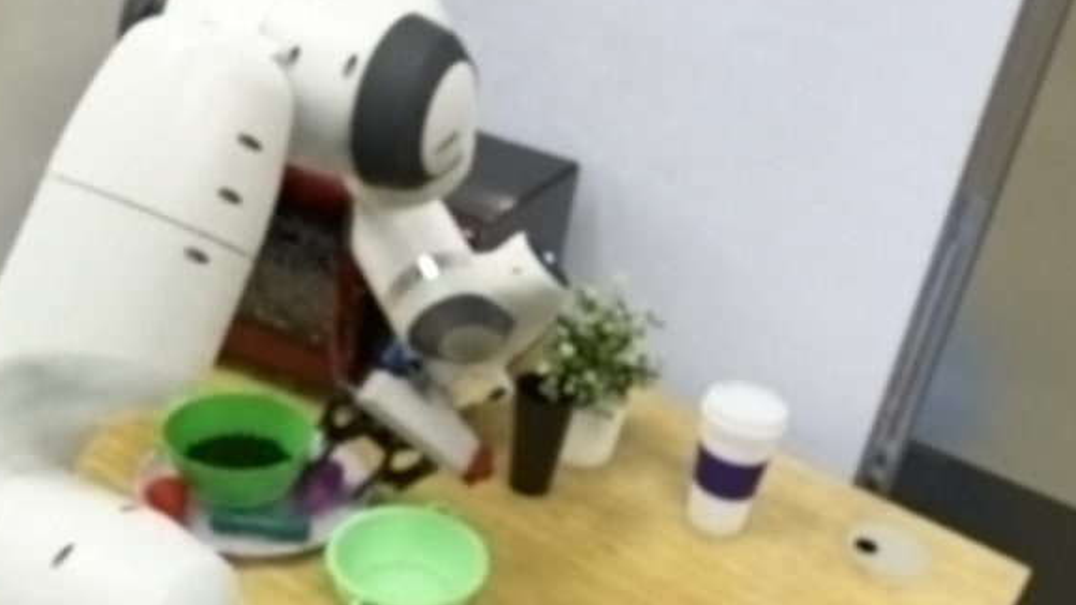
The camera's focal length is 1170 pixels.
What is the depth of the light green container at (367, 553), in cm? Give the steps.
Physical span ≈ 15.2 cm
Edge pixels: (342, 595), (475, 535)
Span in pixels = sqrt((475 - 342)^2 + (595 - 535)^2) = 146 px
Distance from the camera = focal length * physical span / span in pixels = 1170 * 15.2 / 146 = 121.8 cm
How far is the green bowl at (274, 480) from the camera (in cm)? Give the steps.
Physical span ≈ 15.6 cm
Edge pixels: (164, 449), (310, 449)
Span in pixels = 310 - 164 = 146 px
Distance from the camera = focal length * physical span / span in pixels = 1170 * 15.6 / 146 = 125.0 cm
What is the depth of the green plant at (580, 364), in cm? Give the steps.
Physical span ≈ 12.5 cm
Edge pixels: (542, 340), (628, 396)
Span in pixels = sqrt((628 - 542)^2 + (396 - 340)^2) = 103 px
Distance from the camera = focal length * physical span / span in pixels = 1170 * 12.5 / 103 = 142.0 cm
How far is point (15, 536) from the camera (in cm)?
55.4
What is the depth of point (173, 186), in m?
0.567
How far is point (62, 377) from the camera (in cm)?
56.4
